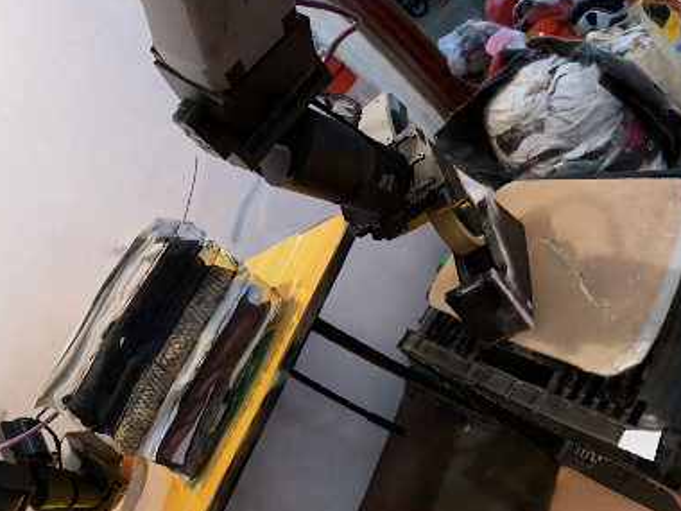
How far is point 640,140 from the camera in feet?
1.843

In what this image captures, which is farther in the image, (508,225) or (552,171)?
(552,171)

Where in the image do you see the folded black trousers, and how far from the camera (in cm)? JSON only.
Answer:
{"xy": [94, 400], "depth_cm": 32.6}

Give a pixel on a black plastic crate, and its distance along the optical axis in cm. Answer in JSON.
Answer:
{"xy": [558, 406], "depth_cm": 28.8}

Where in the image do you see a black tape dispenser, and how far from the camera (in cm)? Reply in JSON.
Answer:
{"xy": [497, 307], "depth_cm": 35.2}

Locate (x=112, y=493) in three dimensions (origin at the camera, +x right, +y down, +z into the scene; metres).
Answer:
(-0.332, 0.349, 0.433)

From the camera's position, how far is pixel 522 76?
2.196ft

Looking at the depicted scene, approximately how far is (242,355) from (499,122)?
63.0 centimetres

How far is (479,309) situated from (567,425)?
0.140 m

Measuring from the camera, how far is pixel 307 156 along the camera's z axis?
0.753 ft

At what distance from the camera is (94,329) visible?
13.50 inches

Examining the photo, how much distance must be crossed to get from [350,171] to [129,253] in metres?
0.267

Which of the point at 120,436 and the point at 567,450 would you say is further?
the point at 567,450

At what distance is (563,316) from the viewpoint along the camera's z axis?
1.092 feet

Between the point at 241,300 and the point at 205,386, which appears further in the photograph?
the point at 241,300

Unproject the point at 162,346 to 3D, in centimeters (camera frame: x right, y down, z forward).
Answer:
(-18.7, 9.7, 37.7)

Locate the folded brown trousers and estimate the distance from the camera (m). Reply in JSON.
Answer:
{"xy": [189, 425], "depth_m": 0.368}

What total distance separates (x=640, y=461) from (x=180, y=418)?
0.420 m

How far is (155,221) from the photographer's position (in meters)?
0.401

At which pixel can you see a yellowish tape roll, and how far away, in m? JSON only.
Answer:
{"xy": [445, 221], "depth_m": 0.371}

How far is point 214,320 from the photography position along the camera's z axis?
41.3 centimetres

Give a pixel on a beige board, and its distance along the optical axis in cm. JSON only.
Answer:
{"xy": [631, 233], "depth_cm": 31.3}

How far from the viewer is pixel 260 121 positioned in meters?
0.206
